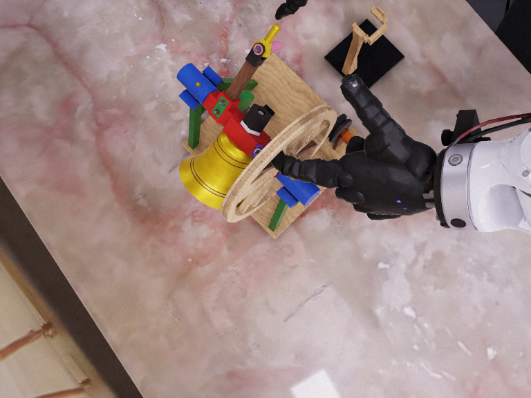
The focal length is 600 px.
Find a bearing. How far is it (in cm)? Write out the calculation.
Position in the image: (191, 74)
Edge pixels: (181, 68), (208, 94)
Apparent size = √((208 - 181)² + (94 - 68)²) = 37 px
Physical size ≈ 4.6 cm
Depth = focal length × physical size / apparent size = 600 × 4.6 / 37 = 74.6 cm
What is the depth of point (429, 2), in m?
0.836
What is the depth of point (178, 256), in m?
0.845
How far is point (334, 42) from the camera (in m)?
0.849
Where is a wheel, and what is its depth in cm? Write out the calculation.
Position in the image: (313, 136)
Edge pixels: (222, 215), (329, 105)
Apparent size = √((329 - 222)² + (215 - 105)²) = 153 px
Physical size ≈ 17.1 cm
Depth = focal length × physical size / apparent size = 600 × 17.1 / 153 = 67.1 cm
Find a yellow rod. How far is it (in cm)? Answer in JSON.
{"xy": [267, 46], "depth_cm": 65.4}
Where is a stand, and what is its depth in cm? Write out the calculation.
Position in the image: (365, 45)
Edge pixels: (351, 33), (389, 72)
Apparent size = √((389 - 351)² + (72 - 33)²) = 54 px
Physical size ≈ 7.7 cm
Depth = focal length × physical size / apparent size = 600 × 7.7 / 54 = 85.6 cm
